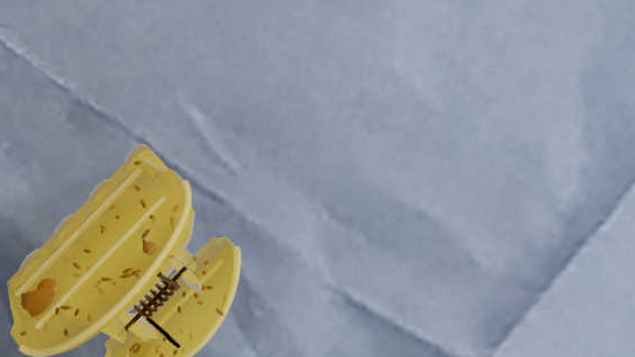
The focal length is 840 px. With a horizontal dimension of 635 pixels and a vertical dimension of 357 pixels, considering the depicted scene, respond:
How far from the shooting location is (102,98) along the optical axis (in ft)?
0.549

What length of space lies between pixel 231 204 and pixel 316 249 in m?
0.019

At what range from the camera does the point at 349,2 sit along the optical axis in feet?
0.539

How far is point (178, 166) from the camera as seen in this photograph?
6.59 inches

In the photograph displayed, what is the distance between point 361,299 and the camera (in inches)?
6.57

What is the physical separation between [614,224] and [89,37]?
109mm

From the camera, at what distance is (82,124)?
167 millimetres

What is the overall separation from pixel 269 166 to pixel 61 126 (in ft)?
0.138

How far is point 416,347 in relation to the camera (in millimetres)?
166

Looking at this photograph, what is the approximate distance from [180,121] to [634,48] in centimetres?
8.8

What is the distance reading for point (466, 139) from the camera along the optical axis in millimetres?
163

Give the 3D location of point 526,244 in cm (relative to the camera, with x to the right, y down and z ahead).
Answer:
(4.0, 1.3, 16.2)

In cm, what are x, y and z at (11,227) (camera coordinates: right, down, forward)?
(-6.1, 1.0, 16.7)

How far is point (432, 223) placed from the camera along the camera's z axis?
0.165 m

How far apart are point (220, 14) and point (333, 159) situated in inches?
1.42

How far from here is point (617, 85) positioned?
16.0cm

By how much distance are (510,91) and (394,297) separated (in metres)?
0.046

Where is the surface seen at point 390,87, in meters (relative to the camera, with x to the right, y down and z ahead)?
(0.014, -0.018, 0.164)
